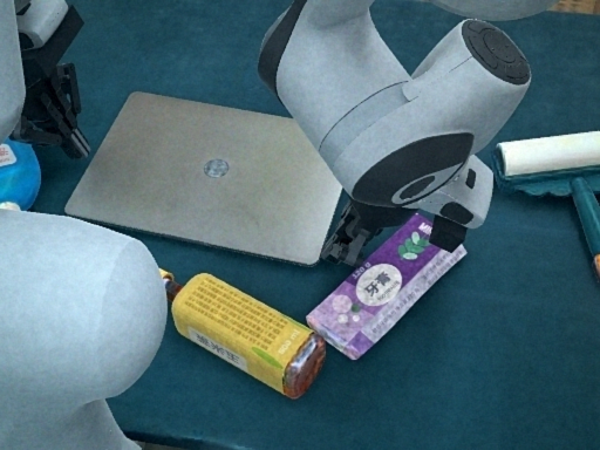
- the surface at (366, 315) range from camera: 915 millimetres.
- excess range of the purple toothpaste box located at (418, 270) relative to the surface at (328, 135): 256 millimetres.
- the surface at (571, 169) range from camera: 1015 millimetres.
- Euclidean distance the purple toothpaste box located at (418, 270) to the silver laptop located at (200, 199): 266 millimetres.
- viewer distance to the silver laptop located at (200, 199): 1029 millimetres.
- the surface at (305, 305) depth: 951 millimetres.
- viewer distance to the surface at (15, 134): 978 millimetres.
